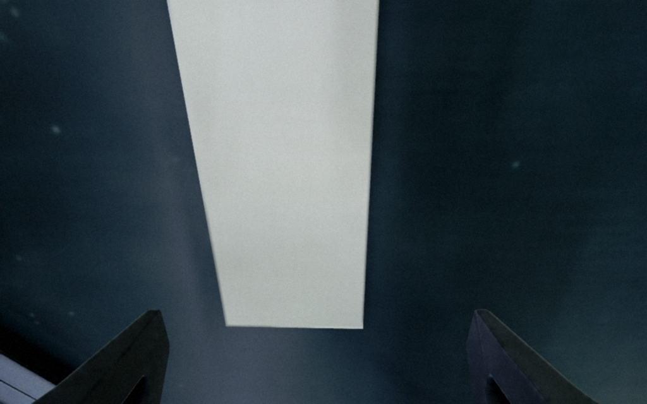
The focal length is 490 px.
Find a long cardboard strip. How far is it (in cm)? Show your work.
Position in the image: (297, 102)
Endpoints: (196, 164), (370, 164)
Span in the image = 370 − 196 = 174 px
True span ≈ 5.1 cm
Depth = focal length × true span ÷ span in the image = 490 × 5.1 ÷ 174 = 14.4 cm
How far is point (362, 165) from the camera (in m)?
0.143
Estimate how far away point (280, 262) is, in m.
0.164
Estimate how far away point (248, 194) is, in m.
0.149
